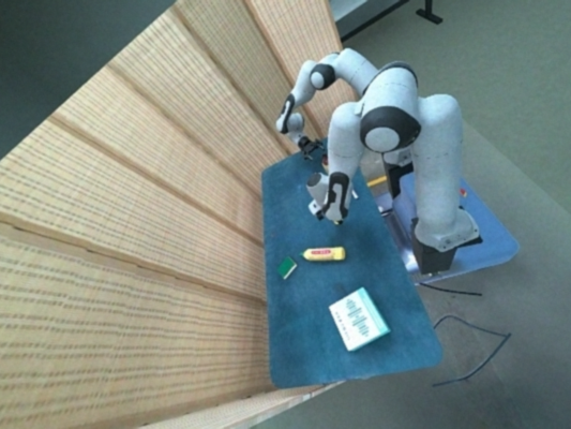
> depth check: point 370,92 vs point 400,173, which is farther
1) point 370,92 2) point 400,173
2
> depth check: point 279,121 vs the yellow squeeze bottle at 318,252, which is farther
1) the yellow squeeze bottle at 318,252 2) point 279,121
2
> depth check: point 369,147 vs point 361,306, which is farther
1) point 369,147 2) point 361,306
2
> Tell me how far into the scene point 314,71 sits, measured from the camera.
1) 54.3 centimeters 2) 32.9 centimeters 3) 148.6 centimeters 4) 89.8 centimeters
4
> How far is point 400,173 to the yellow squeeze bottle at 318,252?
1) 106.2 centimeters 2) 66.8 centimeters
2
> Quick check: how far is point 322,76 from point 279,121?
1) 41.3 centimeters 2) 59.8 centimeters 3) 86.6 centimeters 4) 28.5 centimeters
1
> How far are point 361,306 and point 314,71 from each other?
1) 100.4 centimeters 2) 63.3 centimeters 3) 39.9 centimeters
1
